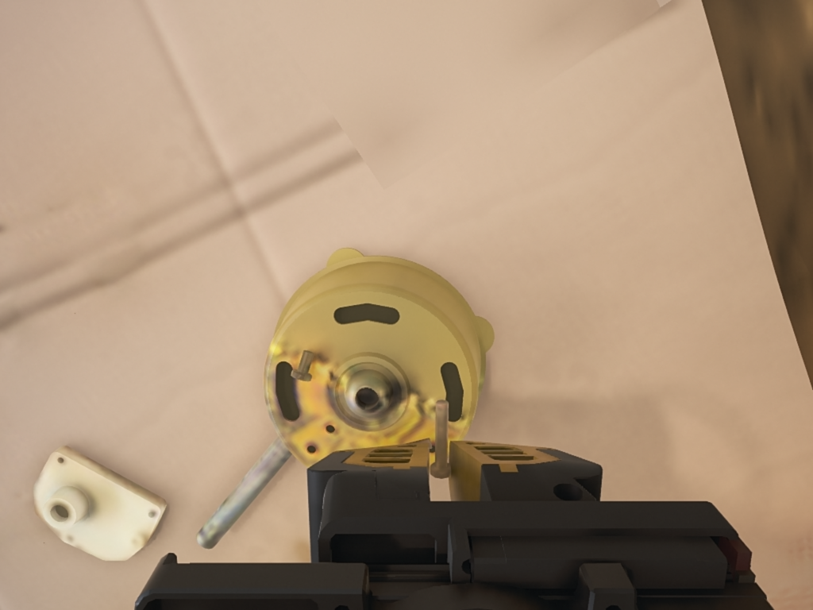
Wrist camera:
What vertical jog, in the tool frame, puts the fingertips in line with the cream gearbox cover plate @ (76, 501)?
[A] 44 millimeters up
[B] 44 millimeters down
B

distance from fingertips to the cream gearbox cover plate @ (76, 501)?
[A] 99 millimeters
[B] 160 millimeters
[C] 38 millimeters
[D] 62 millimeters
B

